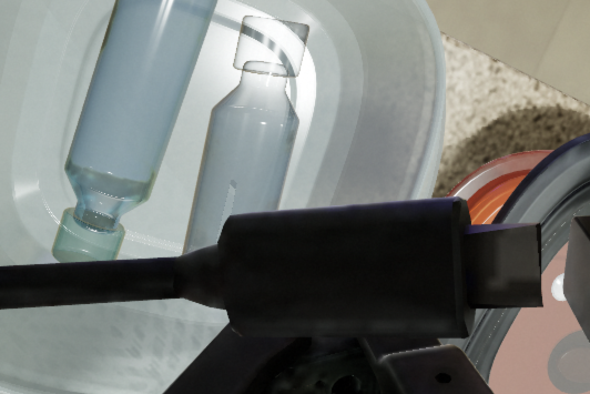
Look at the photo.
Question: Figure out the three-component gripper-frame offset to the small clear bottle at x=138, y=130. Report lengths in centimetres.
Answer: 10.7 cm to the left, 0.3 cm up, 8.8 cm forward

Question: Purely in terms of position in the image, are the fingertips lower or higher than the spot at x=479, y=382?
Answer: higher

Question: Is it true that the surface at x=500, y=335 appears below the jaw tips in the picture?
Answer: yes

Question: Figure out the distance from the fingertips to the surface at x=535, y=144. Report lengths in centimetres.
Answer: 16.5 cm

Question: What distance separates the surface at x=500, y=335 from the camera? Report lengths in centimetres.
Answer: 28.3 cm

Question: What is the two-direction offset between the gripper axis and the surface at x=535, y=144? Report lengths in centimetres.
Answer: 5.4 cm to the right, 2.4 cm down

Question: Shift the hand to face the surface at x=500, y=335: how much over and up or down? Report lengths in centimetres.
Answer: 3.0 cm to the right, 8.2 cm down

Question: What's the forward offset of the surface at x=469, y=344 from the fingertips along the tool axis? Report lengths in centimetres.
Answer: 7.3 cm

